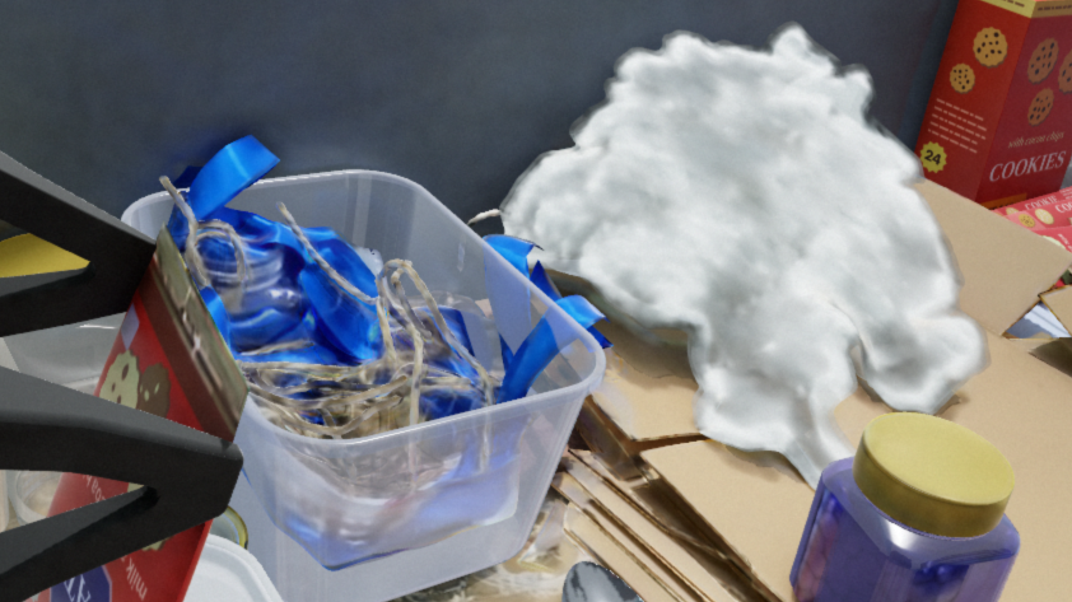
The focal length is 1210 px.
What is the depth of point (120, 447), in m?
0.194
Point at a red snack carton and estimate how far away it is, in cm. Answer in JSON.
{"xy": [1019, 69], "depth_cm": 83.5}
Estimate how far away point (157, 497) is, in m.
0.207
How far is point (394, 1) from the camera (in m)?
0.594
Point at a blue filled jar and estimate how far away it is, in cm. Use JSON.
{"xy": [868, 560], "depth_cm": 44.6}
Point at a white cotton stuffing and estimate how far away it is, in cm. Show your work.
Location: (849, 252)
Edge pixels: (605, 80), (944, 403)
Span in the image = √((944 − 605)² + (403 − 80)²) = 468 px
Real span ≈ 25.1 cm
Depth = focal length × real span / span in the image = 1210 × 25.1 / 468 = 64.9 cm
